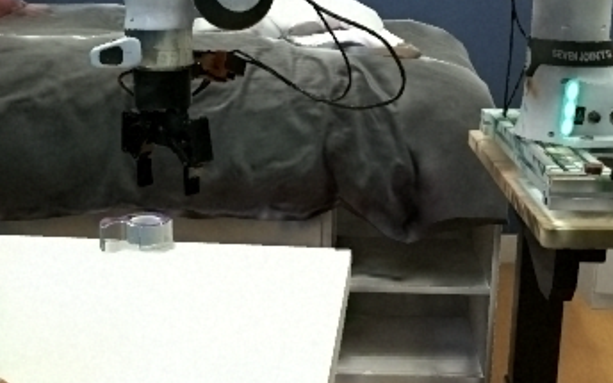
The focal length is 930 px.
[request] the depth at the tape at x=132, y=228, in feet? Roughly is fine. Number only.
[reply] 3
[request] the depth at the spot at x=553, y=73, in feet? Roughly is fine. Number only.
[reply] 4
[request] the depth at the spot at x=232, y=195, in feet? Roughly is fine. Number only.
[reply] 7
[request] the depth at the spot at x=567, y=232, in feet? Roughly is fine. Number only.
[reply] 4
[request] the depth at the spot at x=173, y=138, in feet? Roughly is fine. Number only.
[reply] 4
